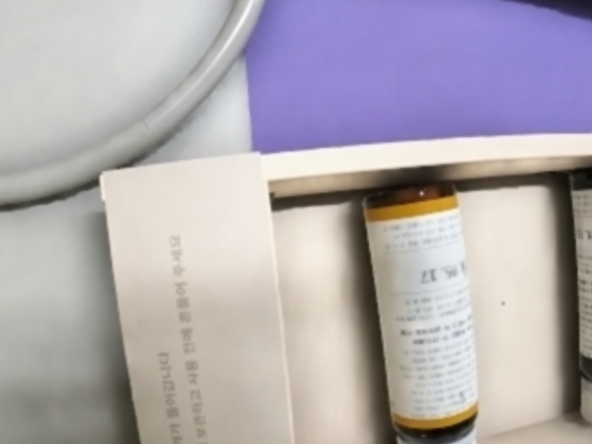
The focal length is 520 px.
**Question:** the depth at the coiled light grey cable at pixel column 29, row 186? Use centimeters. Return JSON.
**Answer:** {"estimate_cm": 12.2}

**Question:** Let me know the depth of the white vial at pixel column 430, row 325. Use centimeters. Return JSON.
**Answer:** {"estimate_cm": 11.7}

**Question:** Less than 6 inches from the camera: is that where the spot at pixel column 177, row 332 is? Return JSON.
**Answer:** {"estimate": true}

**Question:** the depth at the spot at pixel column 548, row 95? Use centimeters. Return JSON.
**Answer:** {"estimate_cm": 15.0}

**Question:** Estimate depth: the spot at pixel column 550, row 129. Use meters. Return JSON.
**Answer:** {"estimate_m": 0.150}

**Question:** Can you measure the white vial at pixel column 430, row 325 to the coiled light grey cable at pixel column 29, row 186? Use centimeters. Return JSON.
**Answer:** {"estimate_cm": 10.6}

